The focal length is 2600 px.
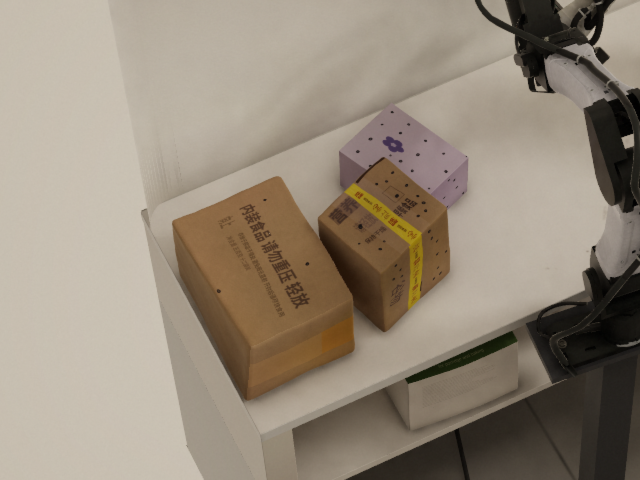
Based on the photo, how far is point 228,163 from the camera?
3.697 m

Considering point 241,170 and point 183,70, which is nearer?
point 183,70

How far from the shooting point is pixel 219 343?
3.527m

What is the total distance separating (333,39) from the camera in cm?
357.8

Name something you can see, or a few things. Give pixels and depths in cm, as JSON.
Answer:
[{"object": "small brown taped box", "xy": [396, 217], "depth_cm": 346.8}]

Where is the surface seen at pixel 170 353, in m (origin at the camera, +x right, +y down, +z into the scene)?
(-0.230, 0.174, 3.998)

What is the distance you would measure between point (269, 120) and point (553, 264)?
446mm

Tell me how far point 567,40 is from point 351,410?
690 mm

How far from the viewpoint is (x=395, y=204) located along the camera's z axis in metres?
3.479

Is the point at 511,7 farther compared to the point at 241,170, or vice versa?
the point at 241,170

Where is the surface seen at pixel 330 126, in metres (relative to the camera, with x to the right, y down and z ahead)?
(0.015, -0.163, 3.740)

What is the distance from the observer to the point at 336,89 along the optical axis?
3675mm

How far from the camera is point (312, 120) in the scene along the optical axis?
145.98 inches

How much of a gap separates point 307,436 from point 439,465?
558 mm

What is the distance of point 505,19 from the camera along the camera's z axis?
3729mm

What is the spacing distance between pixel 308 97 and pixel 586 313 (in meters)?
0.500

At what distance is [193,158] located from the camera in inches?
143.62

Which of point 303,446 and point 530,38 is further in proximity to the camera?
point 303,446
